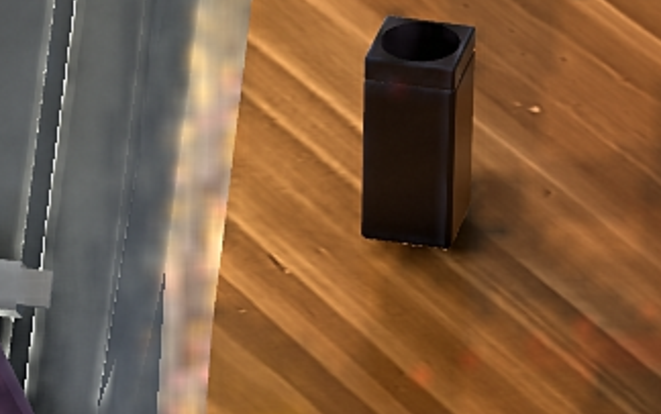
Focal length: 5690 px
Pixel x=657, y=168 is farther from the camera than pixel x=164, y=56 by 44.0 centimeters.
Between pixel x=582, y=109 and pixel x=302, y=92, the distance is 5.4 centimeters.
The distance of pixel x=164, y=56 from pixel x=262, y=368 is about 37.9 centimeters.
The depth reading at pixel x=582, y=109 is 109.0 centimeters.
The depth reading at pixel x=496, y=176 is 106.7 centimeters.
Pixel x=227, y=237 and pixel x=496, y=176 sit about 5.5 centimeters from each other.
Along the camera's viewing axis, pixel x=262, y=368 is 100.7 centimeters out.
